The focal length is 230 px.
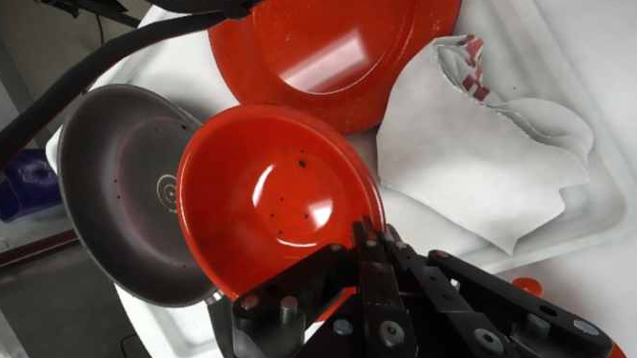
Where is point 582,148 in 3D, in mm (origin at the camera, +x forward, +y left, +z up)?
(159, -187, 22)

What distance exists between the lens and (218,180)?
0.203m

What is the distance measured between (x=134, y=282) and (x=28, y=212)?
147.9 cm

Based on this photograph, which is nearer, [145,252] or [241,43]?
[241,43]

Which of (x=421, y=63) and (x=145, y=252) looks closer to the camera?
(x=421, y=63)

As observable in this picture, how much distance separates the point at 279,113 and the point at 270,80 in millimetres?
155

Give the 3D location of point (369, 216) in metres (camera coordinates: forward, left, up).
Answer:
(0.155, -0.035, -0.025)

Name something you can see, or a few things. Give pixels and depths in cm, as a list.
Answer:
- white cloth [501,160]: 19.2 cm

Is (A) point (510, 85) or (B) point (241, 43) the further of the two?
(B) point (241, 43)

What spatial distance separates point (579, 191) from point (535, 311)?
217 mm

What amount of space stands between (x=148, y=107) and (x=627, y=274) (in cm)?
58.3

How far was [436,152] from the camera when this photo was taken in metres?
0.222

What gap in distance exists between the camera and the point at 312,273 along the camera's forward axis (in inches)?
3.81

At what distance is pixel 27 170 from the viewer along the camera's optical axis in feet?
3.887

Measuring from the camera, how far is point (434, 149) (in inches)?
8.69

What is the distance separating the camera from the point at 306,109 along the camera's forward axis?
0.855 feet

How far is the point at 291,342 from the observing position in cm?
7.3

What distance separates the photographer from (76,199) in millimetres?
373
